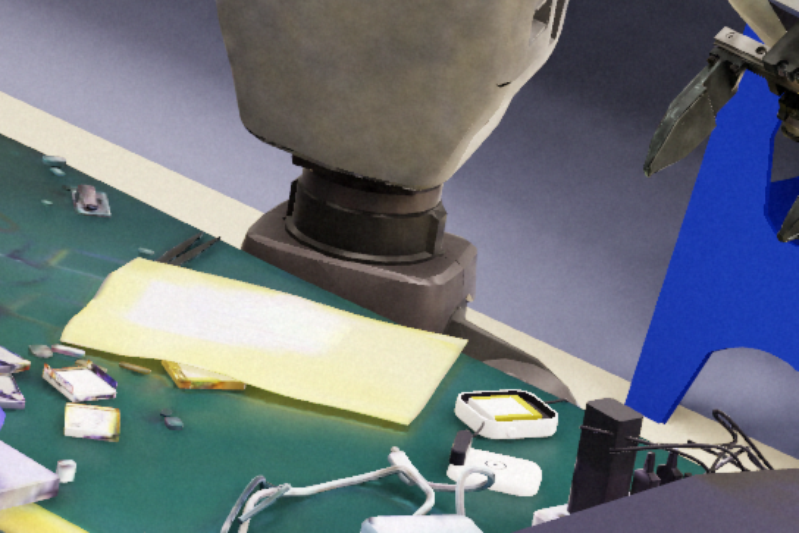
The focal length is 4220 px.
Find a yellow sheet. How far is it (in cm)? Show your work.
Position in the image: (253, 341)
Edge pixels: (94, 297), (439, 381)
Size in pixels = √((439 - 94)² + (381 - 297)²) = 355 px
Actual size ≈ 19.4 cm
Depth = focal length · actual size / size in pixels = 4220 · 19.4 / 355 = 230.6 cm
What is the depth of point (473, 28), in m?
2.400
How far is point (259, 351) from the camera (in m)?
2.276
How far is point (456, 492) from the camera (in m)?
2.047
